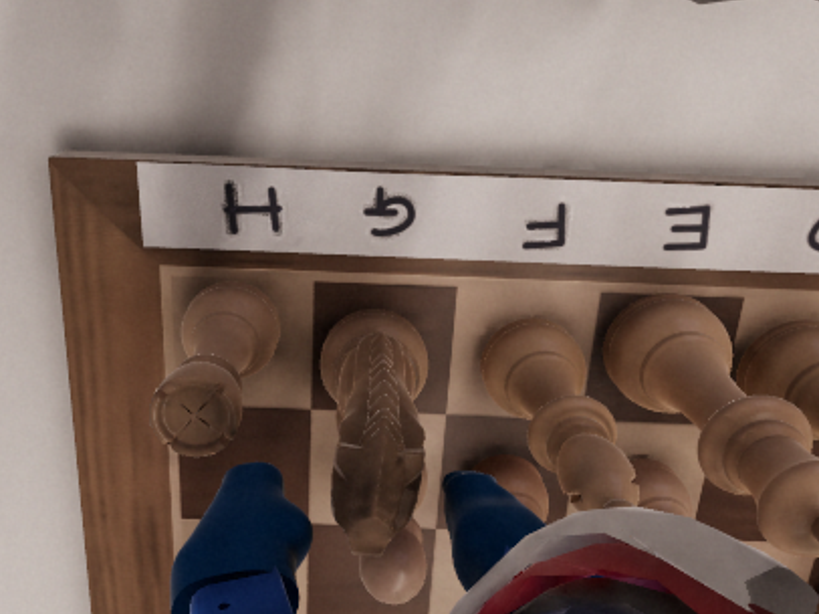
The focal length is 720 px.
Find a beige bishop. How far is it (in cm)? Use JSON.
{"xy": [541, 364], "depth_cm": 18.4}
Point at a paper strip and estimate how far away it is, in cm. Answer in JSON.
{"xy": [529, 231], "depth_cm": 19.1}
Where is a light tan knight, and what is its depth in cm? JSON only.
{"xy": [360, 362], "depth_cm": 17.5}
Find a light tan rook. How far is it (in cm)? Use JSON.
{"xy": [241, 342], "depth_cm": 18.0}
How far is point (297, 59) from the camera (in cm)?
19.2
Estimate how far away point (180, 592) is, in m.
0.105
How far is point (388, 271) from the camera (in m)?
0.197
